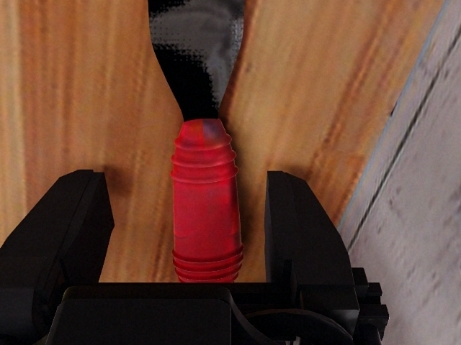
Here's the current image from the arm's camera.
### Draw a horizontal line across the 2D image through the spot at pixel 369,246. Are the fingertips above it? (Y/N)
Y.

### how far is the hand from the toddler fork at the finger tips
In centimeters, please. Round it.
5

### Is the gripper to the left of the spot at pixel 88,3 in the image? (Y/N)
N.

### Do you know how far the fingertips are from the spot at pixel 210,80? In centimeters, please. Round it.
4

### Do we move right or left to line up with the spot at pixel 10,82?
left

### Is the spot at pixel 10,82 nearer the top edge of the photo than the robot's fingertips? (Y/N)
Y.

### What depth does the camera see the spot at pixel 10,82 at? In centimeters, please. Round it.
14

